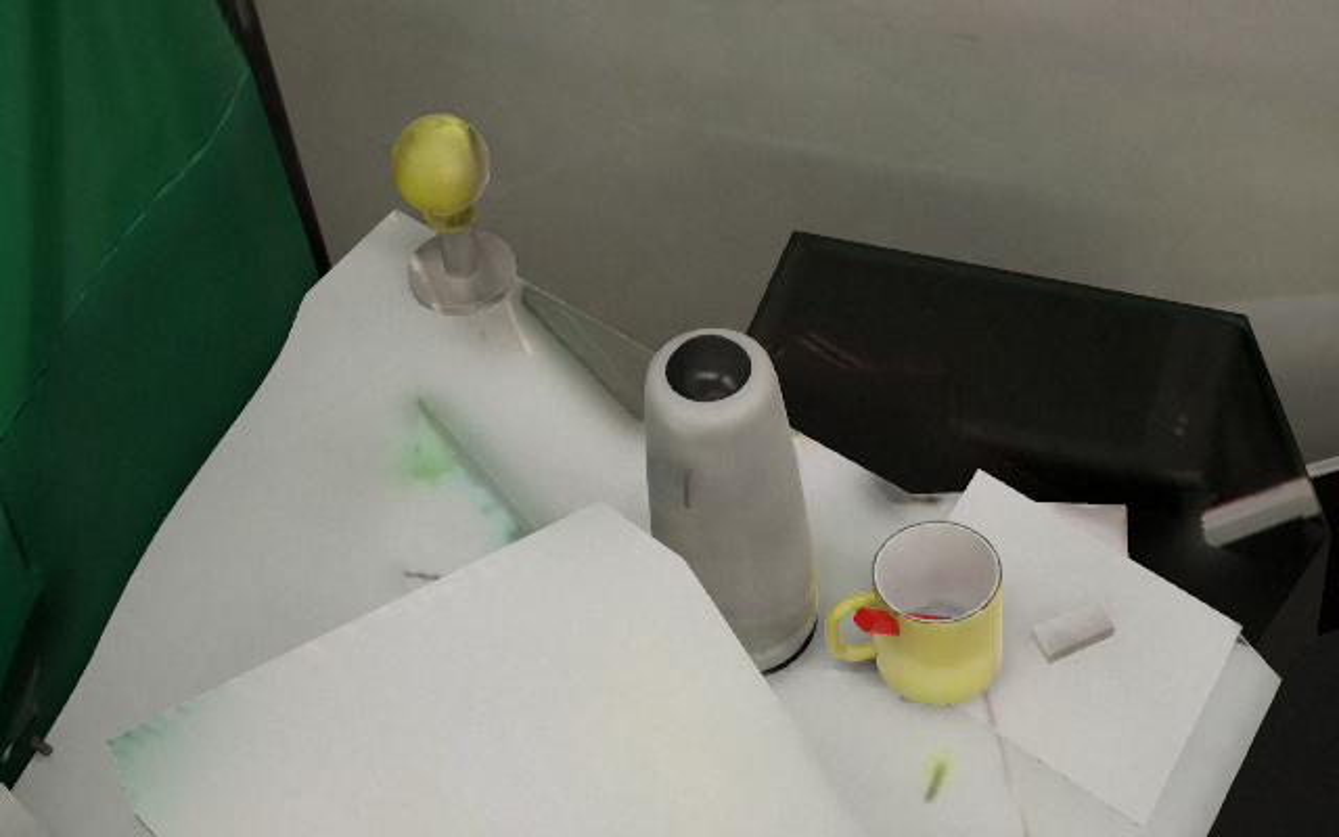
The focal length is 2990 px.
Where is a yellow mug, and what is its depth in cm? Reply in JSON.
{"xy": [959, 553], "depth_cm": 192.1}
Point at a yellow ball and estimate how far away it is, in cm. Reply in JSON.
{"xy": [450, 185], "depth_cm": 209.0}
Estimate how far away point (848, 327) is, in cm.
237.6
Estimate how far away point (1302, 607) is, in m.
2.227
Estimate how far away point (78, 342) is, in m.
1.908
